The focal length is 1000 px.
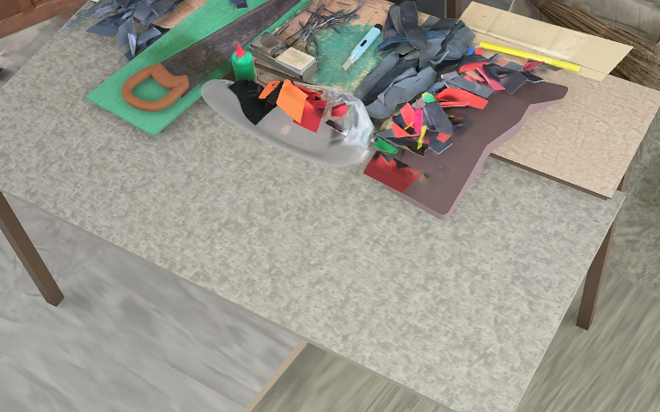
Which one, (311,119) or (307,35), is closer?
(311,119)

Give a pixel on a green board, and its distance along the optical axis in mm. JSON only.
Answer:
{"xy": [216, 20], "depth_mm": 2626}

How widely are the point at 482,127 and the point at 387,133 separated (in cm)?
22.1

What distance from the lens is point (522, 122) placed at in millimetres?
2322

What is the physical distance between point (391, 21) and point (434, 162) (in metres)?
0.481

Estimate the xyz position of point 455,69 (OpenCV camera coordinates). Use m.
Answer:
(0.303, -0.330, 2.419)

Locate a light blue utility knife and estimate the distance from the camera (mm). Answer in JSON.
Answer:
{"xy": [363, 45], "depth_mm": 2513}

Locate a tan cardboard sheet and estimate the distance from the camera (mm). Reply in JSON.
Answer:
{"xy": [536, 38], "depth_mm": 2497}

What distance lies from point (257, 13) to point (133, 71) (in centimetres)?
35.9

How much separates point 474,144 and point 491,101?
135 mm

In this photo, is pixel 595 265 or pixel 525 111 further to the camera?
pixel 595 265

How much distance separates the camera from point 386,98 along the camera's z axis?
7.842 feet

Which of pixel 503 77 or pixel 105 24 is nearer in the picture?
pixel 503 77

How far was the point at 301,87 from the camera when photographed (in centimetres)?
244.2

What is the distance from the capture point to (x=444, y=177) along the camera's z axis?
2.247 m

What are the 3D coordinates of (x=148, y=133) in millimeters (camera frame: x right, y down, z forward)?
(-441, -176, 2425)

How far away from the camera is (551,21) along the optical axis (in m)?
3.359

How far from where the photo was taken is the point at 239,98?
8.056ft

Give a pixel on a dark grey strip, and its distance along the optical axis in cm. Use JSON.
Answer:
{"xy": [387, 64], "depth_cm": 247.8}

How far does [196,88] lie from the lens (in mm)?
2487

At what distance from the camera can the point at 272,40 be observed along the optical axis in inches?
99.24
